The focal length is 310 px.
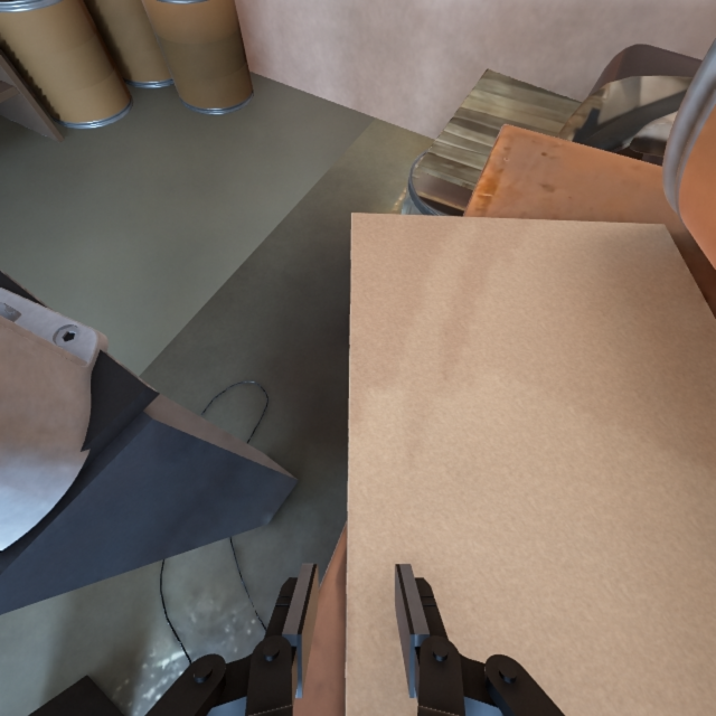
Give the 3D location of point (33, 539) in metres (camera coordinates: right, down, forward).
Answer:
(-0.191, 0.107, 0.185)

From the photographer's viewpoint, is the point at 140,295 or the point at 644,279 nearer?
the point at 644,279

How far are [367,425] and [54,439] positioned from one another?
18.1cm

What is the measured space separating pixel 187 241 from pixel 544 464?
1486 millimetres

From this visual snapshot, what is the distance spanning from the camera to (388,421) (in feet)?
0.70

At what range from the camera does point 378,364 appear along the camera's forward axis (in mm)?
229

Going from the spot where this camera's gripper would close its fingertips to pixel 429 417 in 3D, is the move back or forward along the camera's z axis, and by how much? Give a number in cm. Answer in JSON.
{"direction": "forward", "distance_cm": 7.8}

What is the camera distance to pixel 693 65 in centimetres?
99.8

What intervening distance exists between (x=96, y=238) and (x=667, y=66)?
82.81 inches

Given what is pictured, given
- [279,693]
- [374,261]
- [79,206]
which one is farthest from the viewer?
[79,206]

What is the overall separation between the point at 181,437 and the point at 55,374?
10.0 centimetres

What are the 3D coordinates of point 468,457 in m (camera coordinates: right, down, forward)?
(0.072, 0.065, 0.205)

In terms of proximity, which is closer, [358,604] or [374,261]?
[358,604]

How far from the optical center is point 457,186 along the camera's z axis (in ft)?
3.08

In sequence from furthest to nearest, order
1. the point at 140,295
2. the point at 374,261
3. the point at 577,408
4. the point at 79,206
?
the point at 79,206 > the point at 140,295 > the point at 374,261 > the point at 577,408

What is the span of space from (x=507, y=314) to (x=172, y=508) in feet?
1.20

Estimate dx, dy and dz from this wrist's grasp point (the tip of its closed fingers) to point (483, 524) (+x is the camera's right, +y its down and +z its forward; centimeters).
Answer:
(7.6, -0.2, 5.3)

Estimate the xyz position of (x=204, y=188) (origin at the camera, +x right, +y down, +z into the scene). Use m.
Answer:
(-0.705, -0.777, 1.440)

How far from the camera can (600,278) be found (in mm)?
271

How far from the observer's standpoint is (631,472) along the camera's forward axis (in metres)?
0.20

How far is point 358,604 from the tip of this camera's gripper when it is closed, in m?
0.05

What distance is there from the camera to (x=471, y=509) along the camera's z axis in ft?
0.63

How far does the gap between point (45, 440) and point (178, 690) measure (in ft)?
0.52

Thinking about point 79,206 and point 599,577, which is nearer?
point 599,577

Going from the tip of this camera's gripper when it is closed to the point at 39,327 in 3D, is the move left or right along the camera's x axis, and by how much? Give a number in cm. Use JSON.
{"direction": "left", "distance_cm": 22.2}

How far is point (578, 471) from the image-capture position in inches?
8.04

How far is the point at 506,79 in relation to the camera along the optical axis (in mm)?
763
